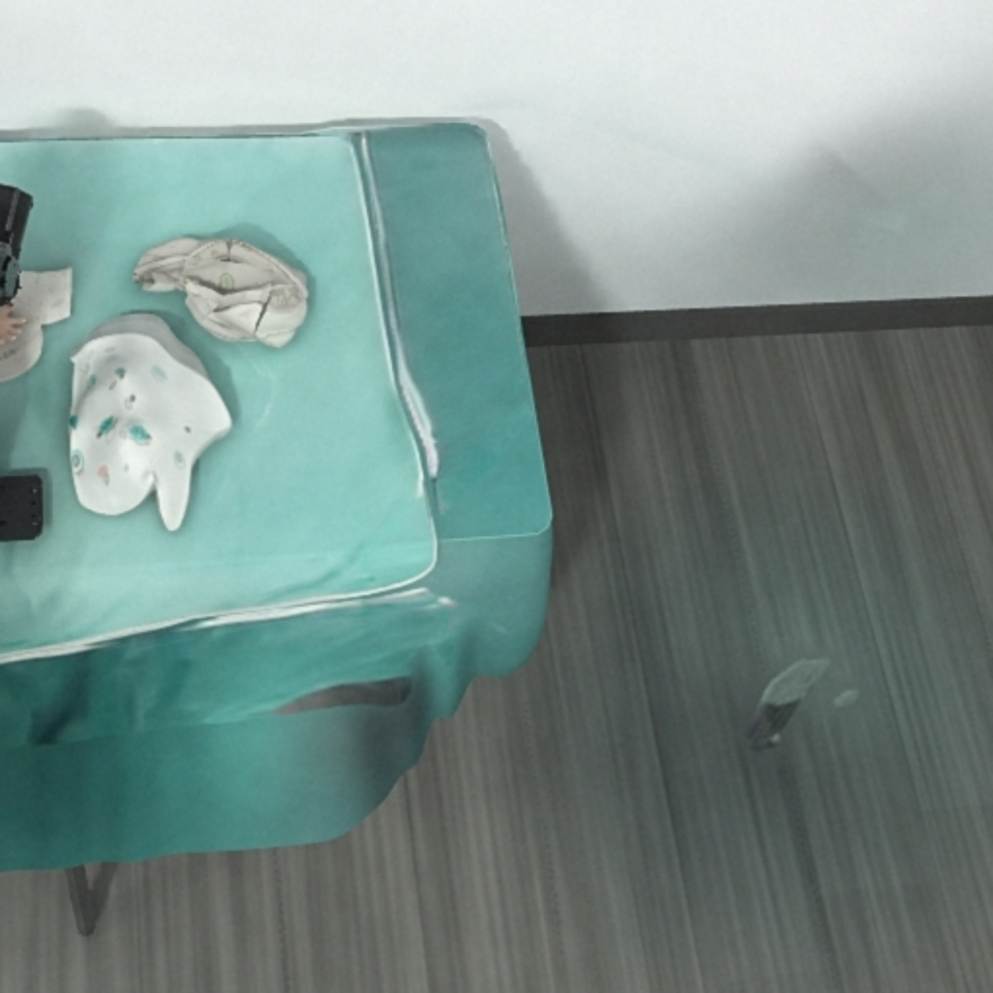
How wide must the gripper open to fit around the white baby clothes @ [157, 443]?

approximately 18 cm

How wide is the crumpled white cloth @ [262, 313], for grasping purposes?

approximately 11 cm

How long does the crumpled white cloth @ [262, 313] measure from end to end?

approximately 21 cm

